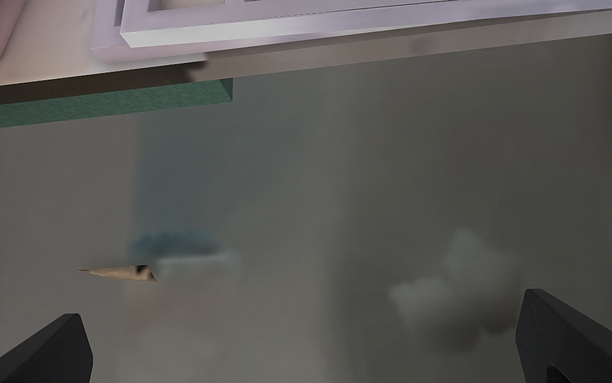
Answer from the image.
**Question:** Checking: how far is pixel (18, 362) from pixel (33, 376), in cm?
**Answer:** About 0.4 centimetres.

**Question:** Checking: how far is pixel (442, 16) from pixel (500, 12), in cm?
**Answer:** About 2.6 centimetres.

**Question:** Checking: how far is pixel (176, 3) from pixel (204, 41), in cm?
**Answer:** About 3.1 centimetres.

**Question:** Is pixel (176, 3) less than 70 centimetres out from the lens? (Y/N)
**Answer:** Y.

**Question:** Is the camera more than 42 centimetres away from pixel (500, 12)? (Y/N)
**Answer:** N.

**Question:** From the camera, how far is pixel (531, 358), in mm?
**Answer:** About 110 millimetres.

